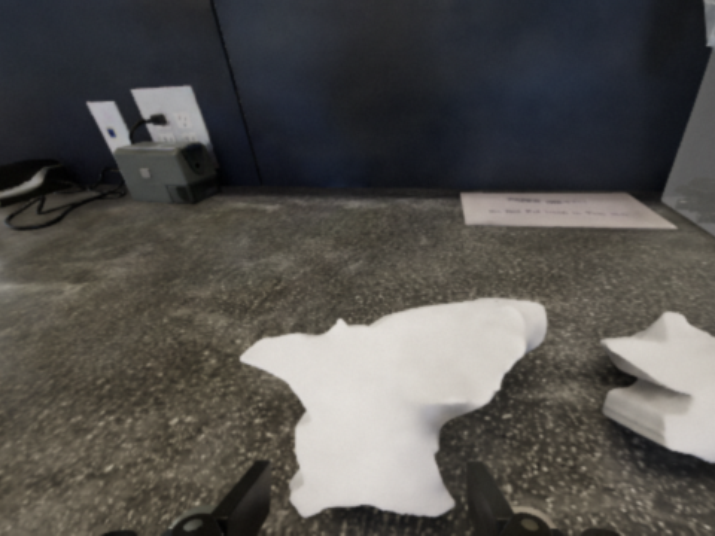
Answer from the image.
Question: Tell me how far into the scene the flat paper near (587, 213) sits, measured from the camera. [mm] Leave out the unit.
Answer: 420

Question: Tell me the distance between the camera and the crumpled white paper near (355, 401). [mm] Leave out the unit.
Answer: 144

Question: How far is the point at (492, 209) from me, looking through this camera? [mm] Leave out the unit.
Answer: 464

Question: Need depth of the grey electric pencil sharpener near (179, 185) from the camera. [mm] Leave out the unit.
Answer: 593

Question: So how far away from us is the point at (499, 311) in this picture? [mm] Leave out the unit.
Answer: 149

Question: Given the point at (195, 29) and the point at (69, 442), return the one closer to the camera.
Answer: point at (69, 442)

